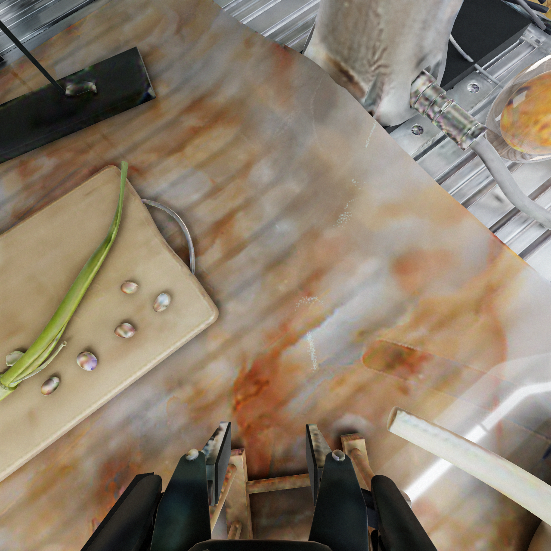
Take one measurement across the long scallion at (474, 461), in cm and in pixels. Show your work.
Real span ≈ 1.8 cm
Edges: (468, 473), (483, 447)
Span in the image = √((483 - 468)² + (473 - 447)²) = 30 px
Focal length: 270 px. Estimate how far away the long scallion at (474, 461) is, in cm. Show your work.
Distance = focal length × real span / span in the image = 270 × 1.8 / 30 = 16.2 cm
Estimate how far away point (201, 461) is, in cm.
12.0
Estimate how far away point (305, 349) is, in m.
0.278
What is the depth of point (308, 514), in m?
0.245
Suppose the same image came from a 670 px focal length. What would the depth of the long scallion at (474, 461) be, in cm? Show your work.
Distance = focal length × real span / span in the image = 670 × 1.8 / 30 = 40.2 cm
